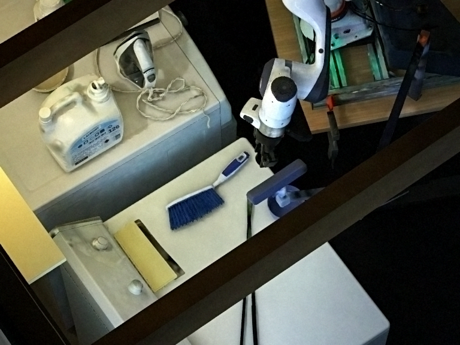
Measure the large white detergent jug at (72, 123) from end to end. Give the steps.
True size ≈ 23.1 cm
Edges: (43, 141), (114, 99)
Size in the image = sqrt((114 - 43)^2 + (141 - 99)^2) = 82 px
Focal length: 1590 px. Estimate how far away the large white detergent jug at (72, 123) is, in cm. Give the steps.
Depth = focal length * true size / size in the image = 1590 * 23.1 / 82 = 447.9 cm
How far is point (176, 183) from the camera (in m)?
4.62
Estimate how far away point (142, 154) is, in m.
4.62
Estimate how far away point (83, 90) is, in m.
4.42
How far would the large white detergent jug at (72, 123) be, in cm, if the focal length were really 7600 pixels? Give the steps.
Depth = focal length * true size / size in the image = 7600 * 23.1 / 82 = 2141.0 cm
